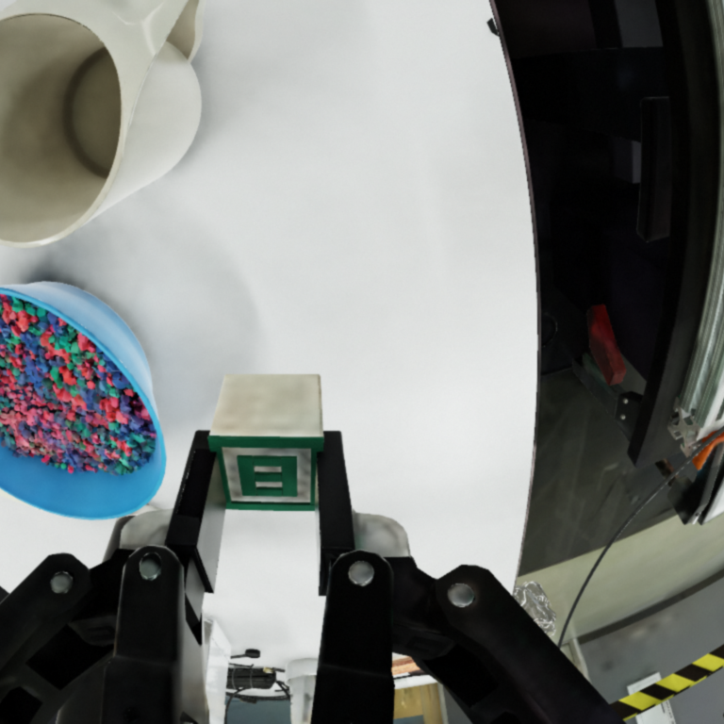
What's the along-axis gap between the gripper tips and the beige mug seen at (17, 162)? About 8.4 centimetres.
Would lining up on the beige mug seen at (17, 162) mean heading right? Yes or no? no
